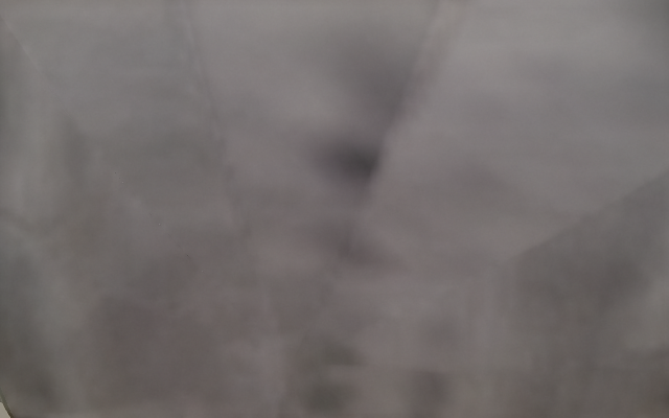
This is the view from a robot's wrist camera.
the surface at [279, 4] camera distance	5.2 centimeters
the surface at [504, 120] z-depth	5.2 centimeters
the surface at [488, 373] / the surface at [48, 120] distance	4.9 centimeters
the surface at [488, 373] z-depth	6.1 centimeters
depth to the surface at [48, 120]	5.5 centimeters
